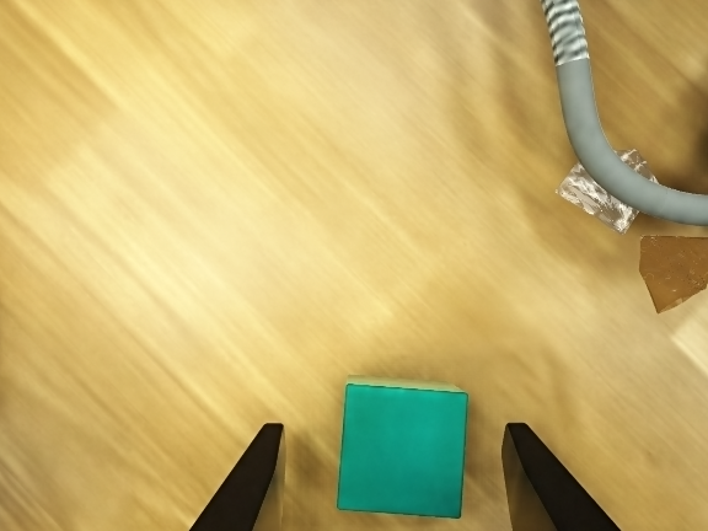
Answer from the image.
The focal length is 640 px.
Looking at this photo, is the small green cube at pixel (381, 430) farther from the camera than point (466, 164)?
no
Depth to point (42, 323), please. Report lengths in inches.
about 6.3 in
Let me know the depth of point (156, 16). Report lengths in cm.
about 16.6 cm
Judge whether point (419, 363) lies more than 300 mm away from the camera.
no
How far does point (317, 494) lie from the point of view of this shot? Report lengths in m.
about 0.156 m
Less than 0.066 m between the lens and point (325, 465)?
no
